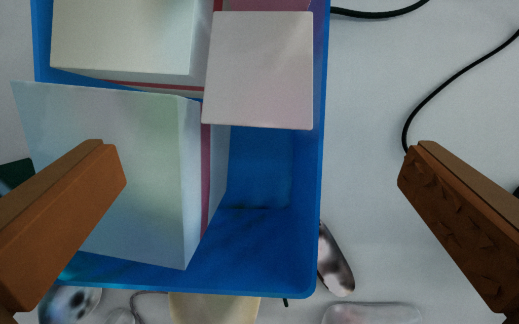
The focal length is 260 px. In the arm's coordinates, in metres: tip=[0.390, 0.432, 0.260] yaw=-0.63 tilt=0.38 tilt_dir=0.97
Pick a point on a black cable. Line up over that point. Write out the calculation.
Black cable: at (507, 42)
Spot straight below the gripper: (262, 129)
Gap right in the picture: about 0.260 m
Gap up in the picture: about 0.095 m
Picture right, in the arm's axes = (cos(yaw), sin(yaw)) = (cos(-0.63), sin(-0.63)) = (0.808, -0.589)
Picture up, in the arm's axes = (-sin(yaw), cos(yaw)) = (0.589, 0.808)
Move = gap right * picture right + gap up * picture up = 0.260 * (0.808, -0.589) + 0.095 * (0.589, 0.808) = (0.266, -0.076) m
New position = tip + move = (0.390, 0.432) + (0.266, -0.076) = (0.656, 0.356) m
Distance to move = sqrt(0.266^2 + (-0.076)^2) = 0.277 m
Lined up before moving (within 0.02 m)? 0.277 >= 0.02, so no
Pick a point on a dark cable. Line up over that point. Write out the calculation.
Dark cable: at (134, 309)
Spot straight below the gripper: (262, 129)
Gap right in the picture: about -0.162 m
Gap up in the picture: about -0.231 m
Picture right, in the arm's axes = (cos(yaw), sin(yaw)) = (cos(-0.63), sin(-0.63)) = (0.808, -0.589)
Picture up, in the arm's axes = (-sin(yaw), cos(yaw)) = (0.589, 0.808)
Move = gap right * picture right + gap up * picture up = -0.162 * (0.808, -0.589) + (-0.231) * (0.589, 0.808) = (-0.267, -0.091) m
New position = tip + move = (0.390, 0.432) + (-0.267, -0.091) = (0.123, 0.341) m
Distance to move = sqrt((-0.267)^2 + (-0.091)^2) = 0.282 m
Lined up before moving (within 0.02 m)? 0.282 >= 0.02, so no
